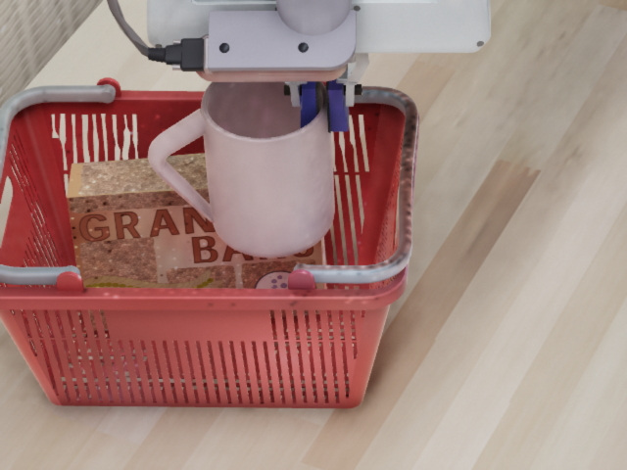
Measure the straight-line distance from the red basket at 152,315 to the point at 256,183. About 0.4 feet
Measure the straight-line distance from the pink mug at 257,179 to the point at 109,167. About 0.6 feet
Measure the straight-line distance from the point at 299,74 to the point at 45,159. About 1.1 feet
